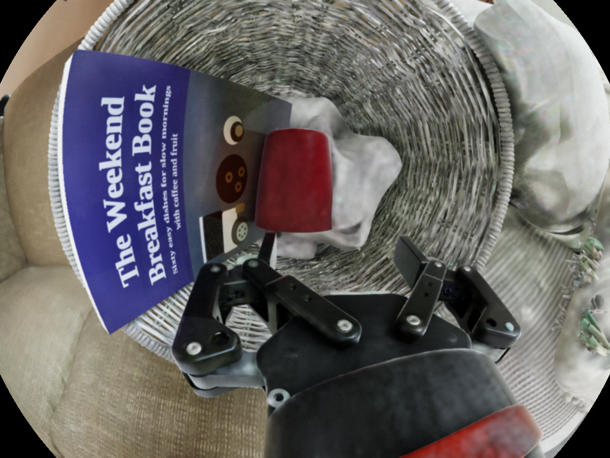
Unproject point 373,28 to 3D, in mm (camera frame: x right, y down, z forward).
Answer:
(46, -136, 112)

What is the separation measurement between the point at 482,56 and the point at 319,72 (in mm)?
171

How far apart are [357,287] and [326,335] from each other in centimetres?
13.8

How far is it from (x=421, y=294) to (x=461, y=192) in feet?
0.343

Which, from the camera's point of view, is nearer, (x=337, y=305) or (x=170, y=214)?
(x=337, y=305)

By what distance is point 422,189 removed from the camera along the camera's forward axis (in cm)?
18.8

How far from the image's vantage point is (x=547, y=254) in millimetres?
162

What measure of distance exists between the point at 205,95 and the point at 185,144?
0.039 m

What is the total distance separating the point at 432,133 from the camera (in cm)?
15.6

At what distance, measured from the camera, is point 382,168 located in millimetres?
207

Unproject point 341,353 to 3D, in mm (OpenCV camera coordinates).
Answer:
(12, 41, 68)

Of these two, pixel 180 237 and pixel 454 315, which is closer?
pixel 454 315

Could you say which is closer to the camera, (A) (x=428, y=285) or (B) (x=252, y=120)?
(A) (x=428, y=285)

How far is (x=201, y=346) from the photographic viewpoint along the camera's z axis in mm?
64

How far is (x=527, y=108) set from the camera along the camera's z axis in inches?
3.00

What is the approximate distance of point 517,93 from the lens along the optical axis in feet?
0.246

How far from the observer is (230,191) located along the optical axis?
0.619 feet

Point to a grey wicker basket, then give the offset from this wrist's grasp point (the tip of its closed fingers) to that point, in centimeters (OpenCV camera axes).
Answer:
(279, 78), offset (-5.3, -18.5, 6.4)

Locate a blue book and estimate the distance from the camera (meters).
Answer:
(182, 155), 0.133 meters
